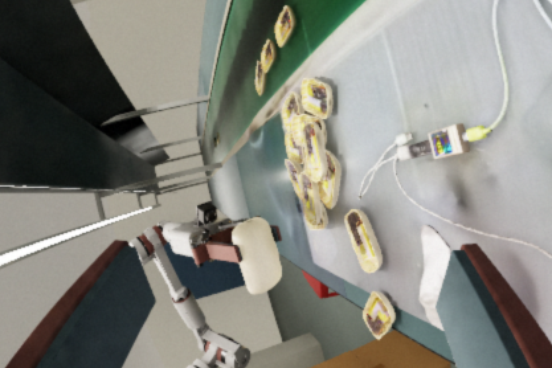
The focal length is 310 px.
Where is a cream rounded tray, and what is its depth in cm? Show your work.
Location: (317, 156)
Endpoints: (310, 121), (320, 181)
Span in the image = √((320 − 310)² + (181 − 121)²) = 61 px
True span ≈ 9.9 cm
Depth = focal length × true span ÷ span in the image = 310 × 9.9 ÷ 61 = 50.3 cm
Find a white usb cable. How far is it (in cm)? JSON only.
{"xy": [478, 134], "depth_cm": 23.2}
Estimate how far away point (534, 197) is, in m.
0.204
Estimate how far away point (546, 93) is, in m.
0.172
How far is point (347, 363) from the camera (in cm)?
171.8
